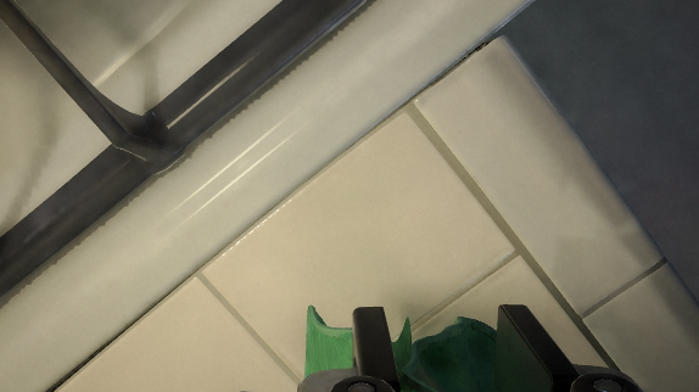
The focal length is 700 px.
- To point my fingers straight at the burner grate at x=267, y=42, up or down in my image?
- up
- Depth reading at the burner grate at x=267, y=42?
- 27.0 cm
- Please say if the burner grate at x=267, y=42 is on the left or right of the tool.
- left
